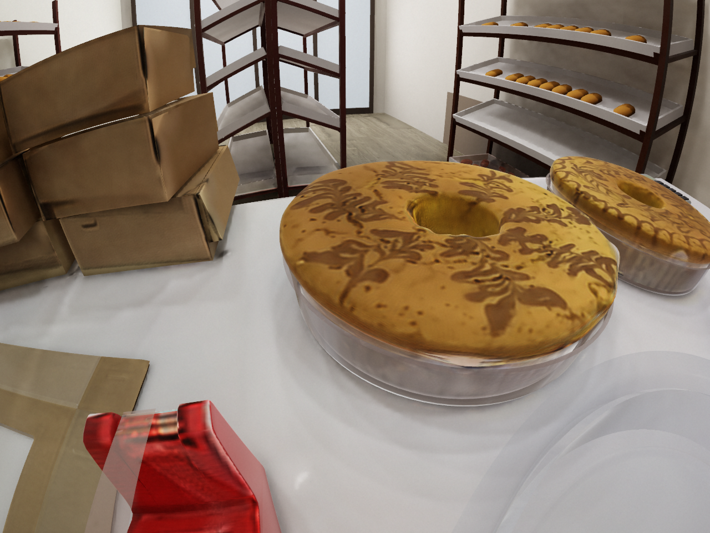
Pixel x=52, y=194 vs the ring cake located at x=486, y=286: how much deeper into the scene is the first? 5.6 cm
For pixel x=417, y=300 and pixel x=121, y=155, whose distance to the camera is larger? pixel x=121, y=155
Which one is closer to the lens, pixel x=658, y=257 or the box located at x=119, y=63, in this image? the box located at x=119, y=63
